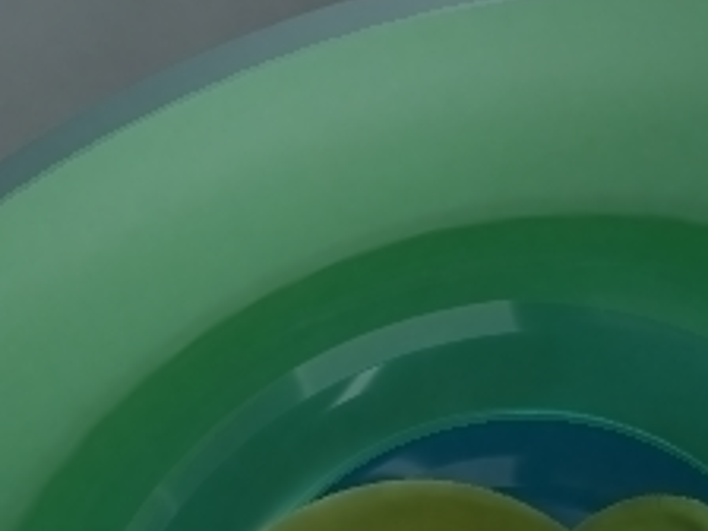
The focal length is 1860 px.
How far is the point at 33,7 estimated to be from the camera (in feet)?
0.61

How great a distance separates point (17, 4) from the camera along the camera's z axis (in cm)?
18.5

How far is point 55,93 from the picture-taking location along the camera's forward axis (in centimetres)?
18.6

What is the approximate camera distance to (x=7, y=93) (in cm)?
18.6
